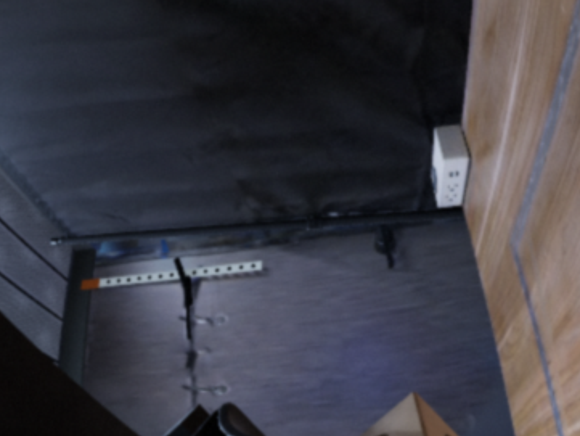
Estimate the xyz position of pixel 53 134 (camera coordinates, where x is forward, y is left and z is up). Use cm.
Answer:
(86.4, 41.4, 14.5)

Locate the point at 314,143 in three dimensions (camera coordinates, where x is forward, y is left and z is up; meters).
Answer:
(0.918, -0.041, 0.128)

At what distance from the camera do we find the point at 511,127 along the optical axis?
0.567m

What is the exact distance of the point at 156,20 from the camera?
0.674 metres

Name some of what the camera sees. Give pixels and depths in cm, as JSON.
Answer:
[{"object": "white box", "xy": [455, 184], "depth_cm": 84.8}]

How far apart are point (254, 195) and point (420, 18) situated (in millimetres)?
505

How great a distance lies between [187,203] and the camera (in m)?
1.081

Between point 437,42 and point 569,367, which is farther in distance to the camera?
point 437,42

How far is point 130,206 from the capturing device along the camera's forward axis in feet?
3.556

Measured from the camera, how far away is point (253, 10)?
0.668m

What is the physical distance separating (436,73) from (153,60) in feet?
1.393

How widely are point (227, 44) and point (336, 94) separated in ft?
0.636

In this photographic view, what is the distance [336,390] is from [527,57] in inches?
66.70

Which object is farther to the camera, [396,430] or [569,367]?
[569,367]

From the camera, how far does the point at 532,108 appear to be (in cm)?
48.8

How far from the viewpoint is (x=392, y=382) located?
193.2cm

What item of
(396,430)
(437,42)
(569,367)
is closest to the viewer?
(396,430)

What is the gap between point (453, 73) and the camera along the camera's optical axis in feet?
2.554
